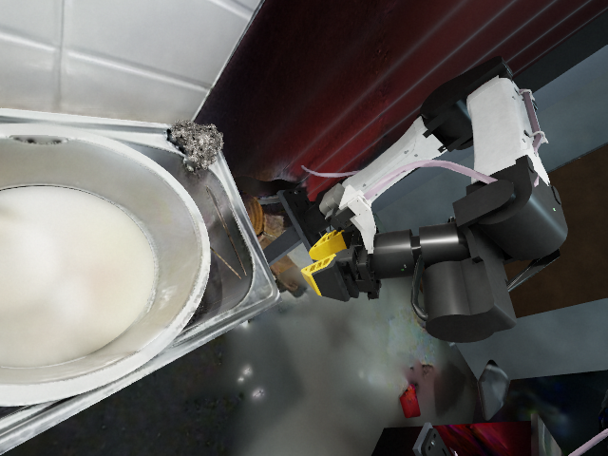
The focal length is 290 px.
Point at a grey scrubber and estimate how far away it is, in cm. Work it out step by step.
Location: (193, 138)
Opposite edges: (181, 121), (214, 154)
Size in the image = √((214 − 181)² + (154 − 121)²) = 47 px
Actual size ≈ 8.3 cm
Distance from the camera = focal length × actual size ÷ size in the image = 290 × 8.3 ÷ 47 = 51.2 cm
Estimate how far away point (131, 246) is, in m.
0.524
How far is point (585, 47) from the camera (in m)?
1.256
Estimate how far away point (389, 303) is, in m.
2.083
